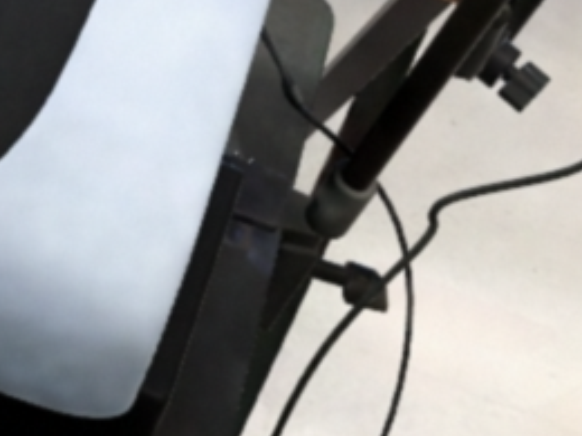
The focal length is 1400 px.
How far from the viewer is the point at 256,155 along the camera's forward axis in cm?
63.8

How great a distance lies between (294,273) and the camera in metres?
0.639

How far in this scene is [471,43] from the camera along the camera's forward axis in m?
0.528

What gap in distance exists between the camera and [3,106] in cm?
40.8

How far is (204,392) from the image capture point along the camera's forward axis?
552mm

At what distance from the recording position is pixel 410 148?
1.753 metres

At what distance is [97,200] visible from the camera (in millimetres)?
400

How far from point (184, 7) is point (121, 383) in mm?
125

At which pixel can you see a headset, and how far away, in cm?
(52, 285), 39.2 cm

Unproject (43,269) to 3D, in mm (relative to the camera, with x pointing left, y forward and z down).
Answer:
(69, 391, 14)

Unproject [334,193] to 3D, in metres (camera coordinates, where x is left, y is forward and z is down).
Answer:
(-0.019, 0.602, -0.011)

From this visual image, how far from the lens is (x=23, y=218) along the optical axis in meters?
0.393

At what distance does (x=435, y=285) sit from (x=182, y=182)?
123.6 centimetres

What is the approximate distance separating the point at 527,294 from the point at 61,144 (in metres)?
1.323

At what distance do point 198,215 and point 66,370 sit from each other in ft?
0.193
